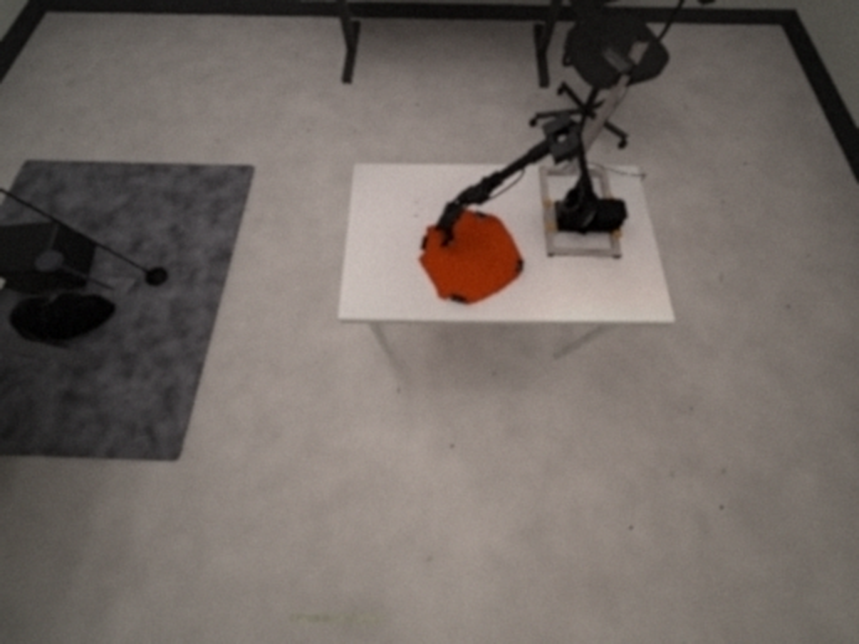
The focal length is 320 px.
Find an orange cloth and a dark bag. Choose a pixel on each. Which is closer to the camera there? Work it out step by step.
Orange cloth: at (494, 265), depth ≈ 99.5 cm
Dark bag: at (52, 321), depth ≈ 153.9 cm
Compare the depths: 99.5 < 153.9
Closer to the camera: orange cloth
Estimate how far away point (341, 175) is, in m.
2.03
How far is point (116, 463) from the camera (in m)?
1.50
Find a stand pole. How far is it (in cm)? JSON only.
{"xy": [156, 279], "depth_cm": 177.1}
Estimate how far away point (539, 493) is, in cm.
145.1
